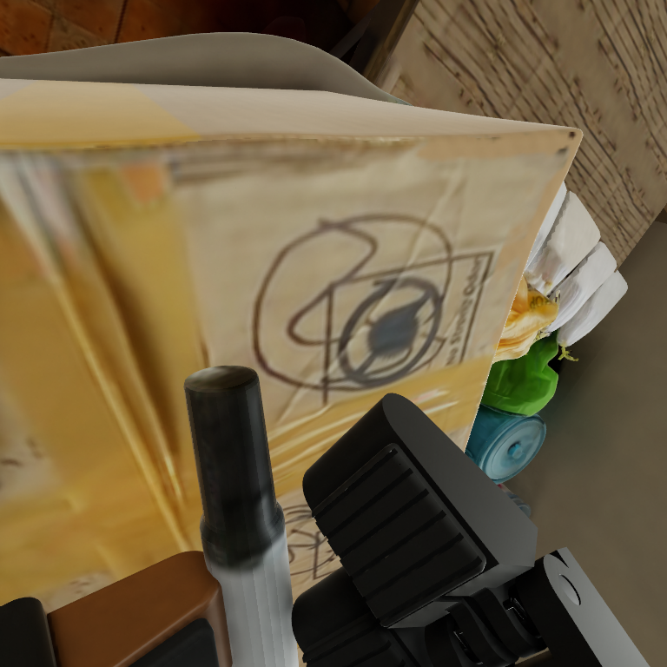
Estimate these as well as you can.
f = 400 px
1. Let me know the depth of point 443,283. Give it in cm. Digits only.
14.3
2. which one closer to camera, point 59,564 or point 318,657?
point 318,657
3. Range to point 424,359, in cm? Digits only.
16.2
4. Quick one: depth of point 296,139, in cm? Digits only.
9.3
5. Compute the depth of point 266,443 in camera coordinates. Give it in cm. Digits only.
7.4
